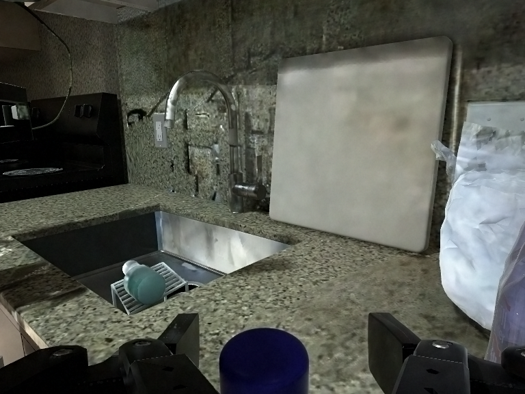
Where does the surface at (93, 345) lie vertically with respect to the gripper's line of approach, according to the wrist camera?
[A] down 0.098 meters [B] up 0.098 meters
A
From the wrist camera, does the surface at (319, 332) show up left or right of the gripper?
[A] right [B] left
A
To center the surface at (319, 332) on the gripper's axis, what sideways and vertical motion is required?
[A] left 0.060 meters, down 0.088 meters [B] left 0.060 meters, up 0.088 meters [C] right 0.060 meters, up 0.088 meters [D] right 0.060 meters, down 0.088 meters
D
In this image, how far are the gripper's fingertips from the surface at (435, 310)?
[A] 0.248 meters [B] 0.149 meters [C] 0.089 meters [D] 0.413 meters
D
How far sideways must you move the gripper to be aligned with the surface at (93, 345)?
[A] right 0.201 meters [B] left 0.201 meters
B
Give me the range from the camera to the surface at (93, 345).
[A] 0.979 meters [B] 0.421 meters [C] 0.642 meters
B
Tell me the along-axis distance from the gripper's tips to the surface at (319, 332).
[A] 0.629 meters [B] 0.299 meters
B
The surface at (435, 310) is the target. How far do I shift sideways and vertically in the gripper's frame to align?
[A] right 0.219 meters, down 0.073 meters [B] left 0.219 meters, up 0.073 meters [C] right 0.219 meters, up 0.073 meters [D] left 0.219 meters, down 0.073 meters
A
